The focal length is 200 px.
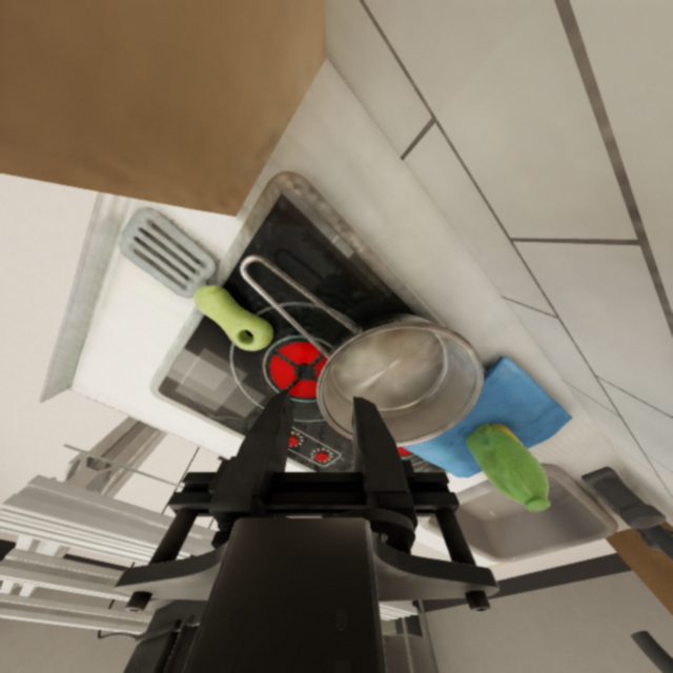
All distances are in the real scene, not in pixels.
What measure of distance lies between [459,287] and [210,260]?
145mm

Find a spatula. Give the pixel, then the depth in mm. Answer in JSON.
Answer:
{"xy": [228, 312], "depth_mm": 111}

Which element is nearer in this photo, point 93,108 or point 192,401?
point 93,108

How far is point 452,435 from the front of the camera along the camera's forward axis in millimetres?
168

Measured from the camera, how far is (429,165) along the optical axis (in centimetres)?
7.9

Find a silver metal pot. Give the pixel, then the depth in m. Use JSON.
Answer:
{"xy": [408, 379], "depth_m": 0.146}

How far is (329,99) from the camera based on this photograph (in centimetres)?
8.3

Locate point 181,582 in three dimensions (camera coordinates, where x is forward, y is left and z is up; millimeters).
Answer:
(48, 38, -60)

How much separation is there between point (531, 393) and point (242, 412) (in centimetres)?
23.1

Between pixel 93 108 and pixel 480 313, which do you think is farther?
pixel 480 313

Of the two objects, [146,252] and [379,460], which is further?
[146,252]

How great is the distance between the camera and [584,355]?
0.098 m

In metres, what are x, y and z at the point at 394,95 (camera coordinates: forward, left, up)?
(0.065, -0.019, 0.081)

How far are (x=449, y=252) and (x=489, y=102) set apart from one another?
0.236ft

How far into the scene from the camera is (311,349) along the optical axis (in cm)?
13.6

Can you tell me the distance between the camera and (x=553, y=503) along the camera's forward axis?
1.032ft

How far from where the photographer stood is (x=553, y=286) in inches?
3.00

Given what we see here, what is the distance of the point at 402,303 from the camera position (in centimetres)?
12.0

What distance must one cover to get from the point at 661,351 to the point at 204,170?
0.510 ft
